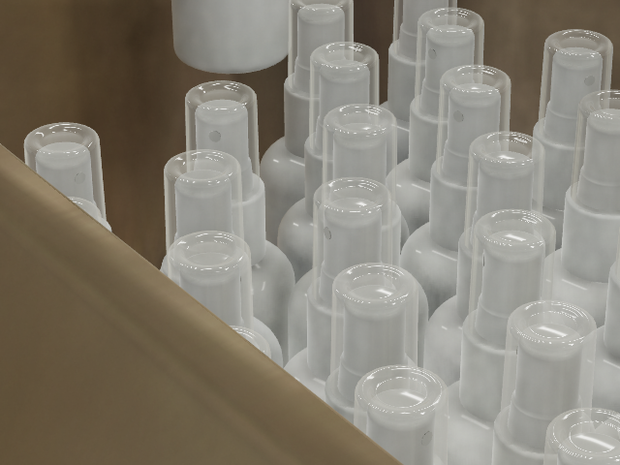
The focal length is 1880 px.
What is the range offset of the spot at pixel x=404, y=156 behind the spot at pixel x=139, y=411?
A: 13 cm
B: 29 cm
C: 63 cm
D: 6 cm
-> B: 29 cm
Could you estimate how far the spot at pixel x=347, y=414 is from the camera?
A: 67 cm
B: 43 cm
-> B: 43 cm
between the spot at pixel x=607, y=327 and the spot at pixel x=380, y=48 which is further from camera
A: the spot at pixel x=380, y=48
B: the spot at pixel x=607, y=327
-> A: the spot at pixel x=380, y=48
Checking: how far is the spot at pixel x=130, y=181 from my camera right now?
A: 69 cm
B: 39 cm
C: 120 cm
-> A: 69 cm
What's the distance from my viewpoint to the spot at pixel x=14, y=276?
A: 56 cm
B: 21 cm
C: 34 cm
-> C: 34 cm
